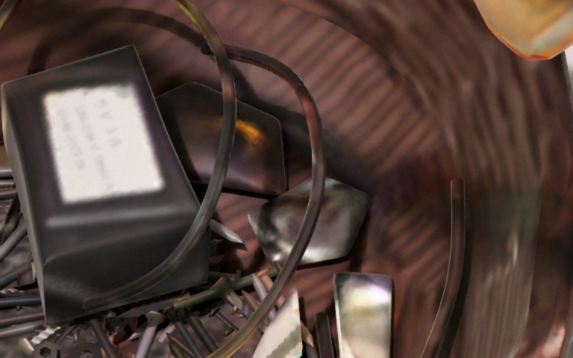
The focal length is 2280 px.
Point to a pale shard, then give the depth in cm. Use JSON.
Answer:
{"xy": [282, 344], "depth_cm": 55.9}

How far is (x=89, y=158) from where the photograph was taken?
0.555 metres

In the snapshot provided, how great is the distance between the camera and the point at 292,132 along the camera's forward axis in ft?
1.988

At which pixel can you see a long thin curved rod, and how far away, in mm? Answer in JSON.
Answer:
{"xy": [431, 350], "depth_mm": 538}

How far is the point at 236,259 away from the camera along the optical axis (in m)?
0.585

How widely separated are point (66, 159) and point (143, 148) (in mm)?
19

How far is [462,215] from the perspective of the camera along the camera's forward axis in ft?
1.815

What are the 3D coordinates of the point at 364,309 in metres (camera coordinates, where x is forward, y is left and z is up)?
(0.567, -0.019, -0.032)

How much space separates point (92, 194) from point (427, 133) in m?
0.093

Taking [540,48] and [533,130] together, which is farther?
[533,130]

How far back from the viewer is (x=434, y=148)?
1.917ft

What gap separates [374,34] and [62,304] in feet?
0.368

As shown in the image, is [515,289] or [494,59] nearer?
[515,289]

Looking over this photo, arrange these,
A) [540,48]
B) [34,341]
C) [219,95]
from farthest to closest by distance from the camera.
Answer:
1. [219,95]
2. [34,341]
3. [540,48]

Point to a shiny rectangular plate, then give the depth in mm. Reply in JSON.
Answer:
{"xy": [356, 297], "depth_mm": 569}

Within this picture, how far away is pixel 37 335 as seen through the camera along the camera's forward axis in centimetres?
56.3

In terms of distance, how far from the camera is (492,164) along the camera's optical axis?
1.838 ft

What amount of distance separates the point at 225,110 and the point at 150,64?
68 millimetres

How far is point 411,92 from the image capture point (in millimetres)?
592

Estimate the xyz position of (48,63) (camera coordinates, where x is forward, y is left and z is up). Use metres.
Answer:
(0.607, 0.063, 0.031)
